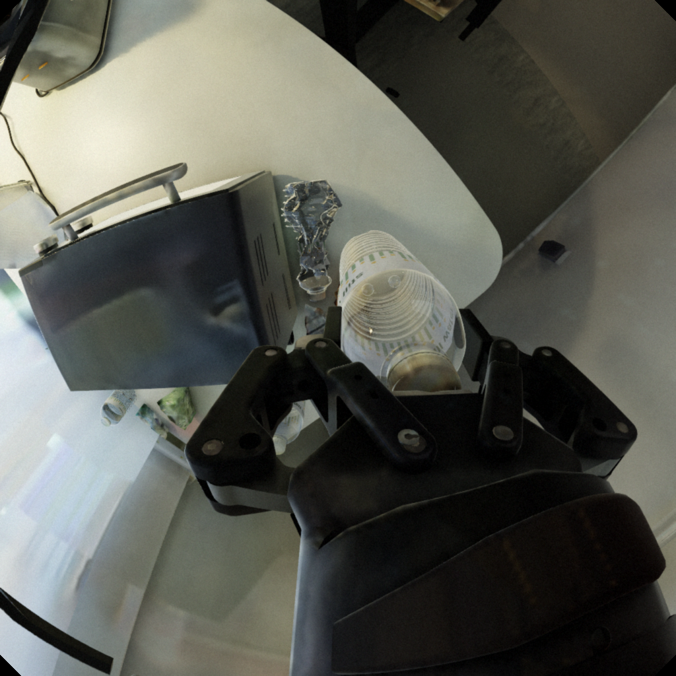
What depth does the camera see the green bag seen at [182, 405] at?
[a] 579 millimetres
[b] 124 millimetres
[c] 268 millimetres
[a] 579 millimetres
Am I right that the spot at [589, 186] is closer to the camera than the black toaster oven seen at [156, 282], or not?
[a] Yes
[b] No
[b] No
How far back from the lens is the water bottle seen at [112, 406]?
[a] 326 millimetres
[b] 541 millimetres
[b] 541 millimetres
Check which of the spot at [327, 492] and the spot at [99, 368] is farther from the camera.
[a] the spot at [327, 492]
[b] the spot at [99, 368]
[b] the spot at [99, 368]
Say the depth of the crumpled plastic bottle seen at [306, 207].
[a] 651 millimetres
[b] 391 millimetres
[c] 1083 millimetres
[b] 391 millimetres
For this image, determine the depth of the spot at [464, 32].
[a] 459 millimetres
[b] 211 millimetres
[a] 459 millimetres
Determine whether the spot at [211, 344] is located at a distance greater than 160 millimetres from the camera.
[a] Yes
[b] No
[a] Yes
What's the camera depth reading for the spot at [540, 291]?
[a] 222 millimetres
[b] 454 millimetres
[c] 925 millimetres
[d] 1888 millimetres
[c] 925 millimetres
